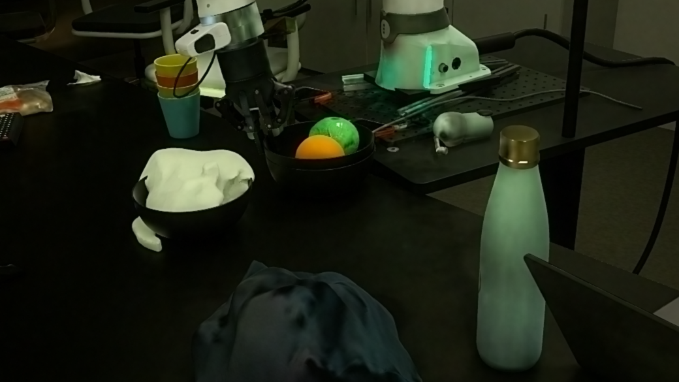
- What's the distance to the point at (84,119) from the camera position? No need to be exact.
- Its depth is about 158 cm.
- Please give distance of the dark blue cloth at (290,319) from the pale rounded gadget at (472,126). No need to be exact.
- Somewhere around 69 cm.
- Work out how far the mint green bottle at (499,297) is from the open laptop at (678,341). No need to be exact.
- Somewhere around 21 cm.
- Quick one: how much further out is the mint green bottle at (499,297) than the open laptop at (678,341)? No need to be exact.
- by 19 cm
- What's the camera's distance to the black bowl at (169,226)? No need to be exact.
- Roughly 104 cm.
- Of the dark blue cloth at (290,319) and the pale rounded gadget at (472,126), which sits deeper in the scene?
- Farther: the pale rounded gadget
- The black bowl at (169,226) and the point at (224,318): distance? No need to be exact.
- roughly 28 cm
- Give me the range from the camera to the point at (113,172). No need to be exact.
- Roughly 132 cm.
